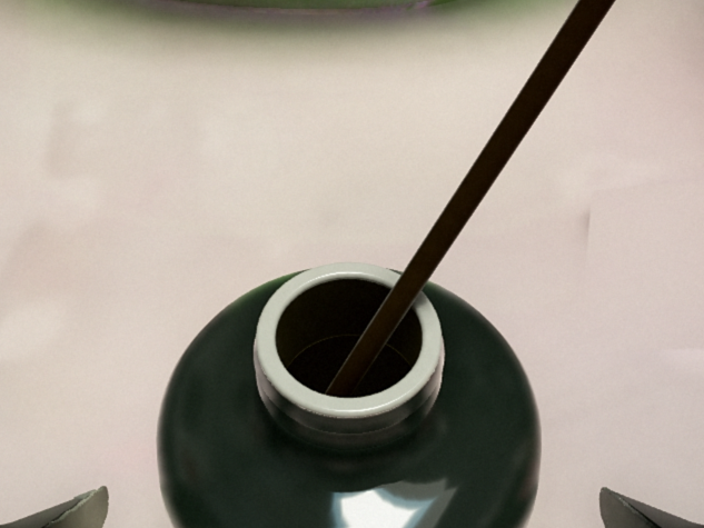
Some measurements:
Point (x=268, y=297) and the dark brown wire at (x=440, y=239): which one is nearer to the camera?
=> The dark brown wire at (x=440, y=239)
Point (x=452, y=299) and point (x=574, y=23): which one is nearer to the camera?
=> Point (x=574, y=23)
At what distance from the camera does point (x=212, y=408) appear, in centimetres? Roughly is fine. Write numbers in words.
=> Fourteen centimetres
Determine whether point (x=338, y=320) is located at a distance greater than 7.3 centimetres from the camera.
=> Yes
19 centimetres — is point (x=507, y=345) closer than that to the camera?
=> Yes
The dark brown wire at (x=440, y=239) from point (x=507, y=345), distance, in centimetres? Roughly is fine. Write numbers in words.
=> Three centimetres
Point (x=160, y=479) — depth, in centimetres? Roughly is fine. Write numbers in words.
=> Fourteen centimetres
